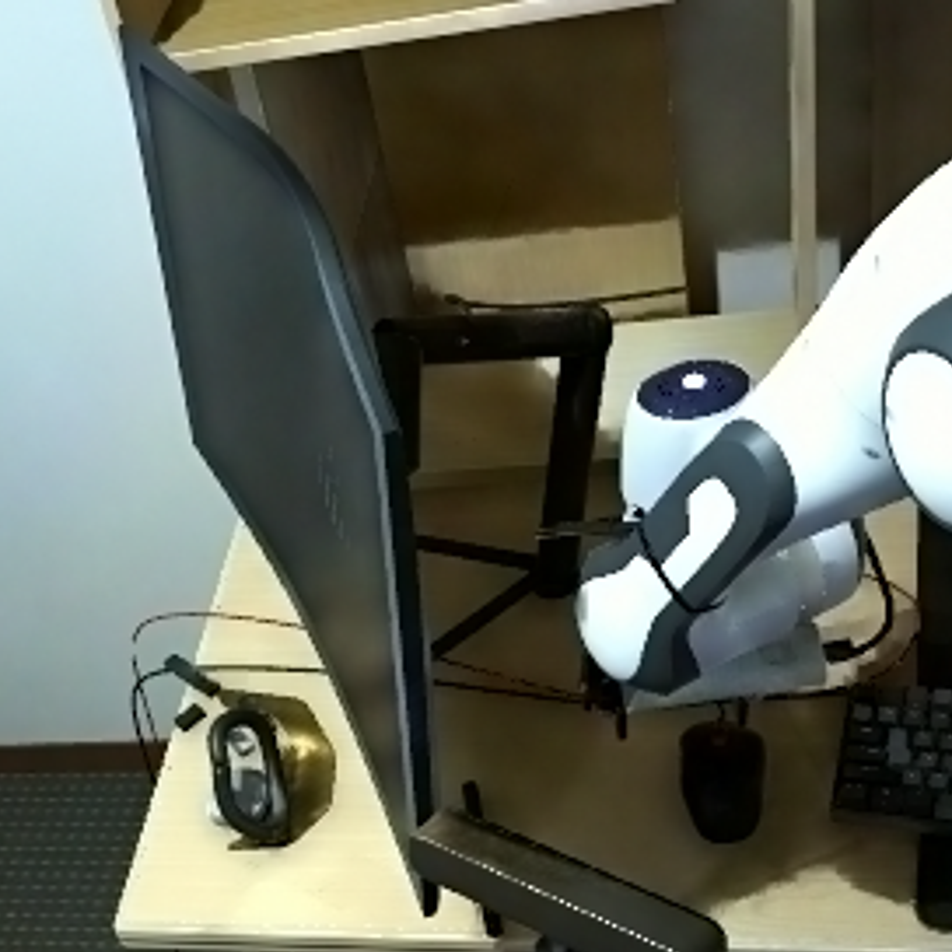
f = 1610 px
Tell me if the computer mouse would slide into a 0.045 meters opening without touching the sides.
no

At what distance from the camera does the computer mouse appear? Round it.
1.3 meters

